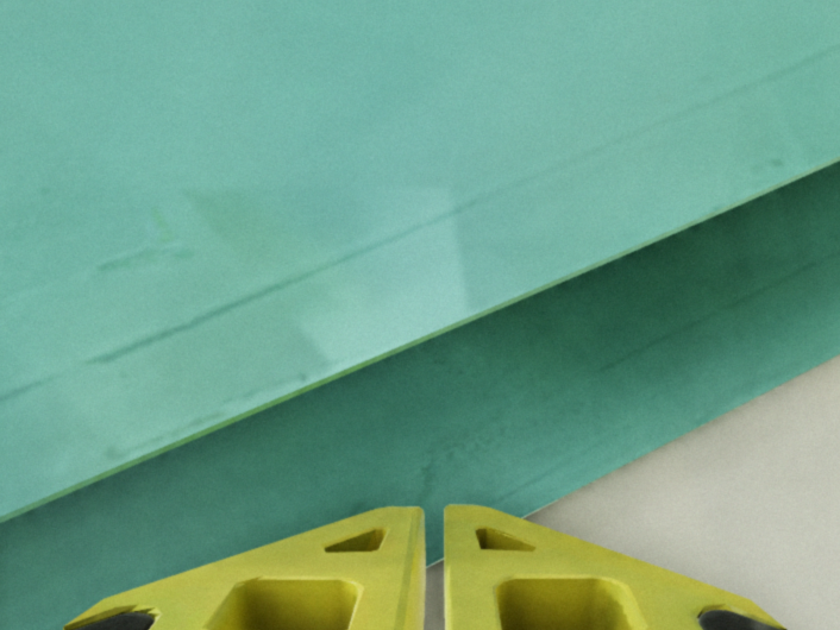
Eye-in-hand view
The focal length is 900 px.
1. Distance of point (511, 480) from the lens?
5 inches
2. Straight-line distance, gripper fingertips to point (105, 233)?
2 inches
